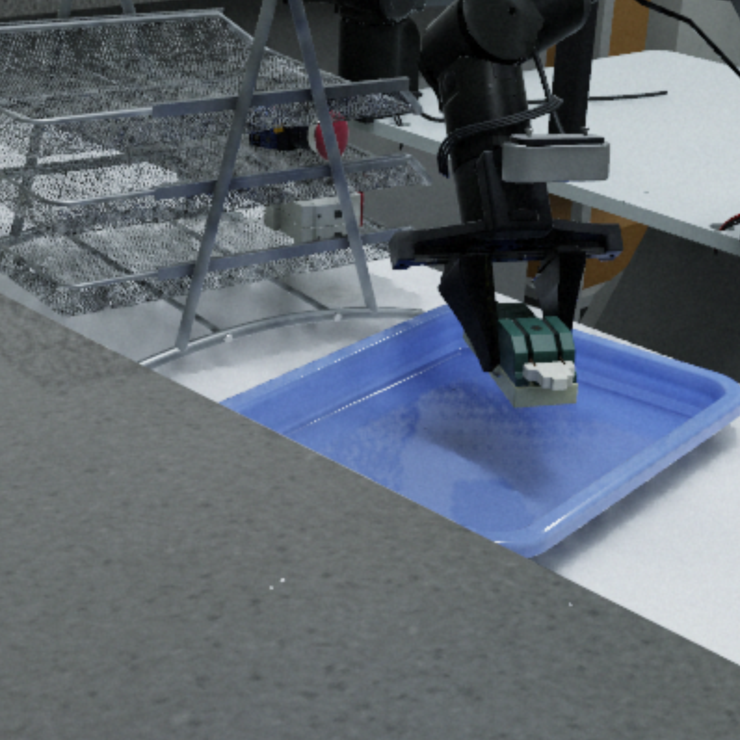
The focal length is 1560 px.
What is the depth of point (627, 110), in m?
1.933
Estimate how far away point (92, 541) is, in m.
0.725
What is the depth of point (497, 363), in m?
1.005
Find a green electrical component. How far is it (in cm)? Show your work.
Pixel: (553, 376)
Edge pixels: (500, 354), (575, 354)
Size in the image = 575 - 500 = 75 px
Real size ≈ 4.8 cm
Distance from the camera = focal length × real size / size in the image = 1560 × 4.8 / 75 = 99.8 cm
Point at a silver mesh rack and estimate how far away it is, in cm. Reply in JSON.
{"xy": [218, 192], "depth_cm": 109.3}
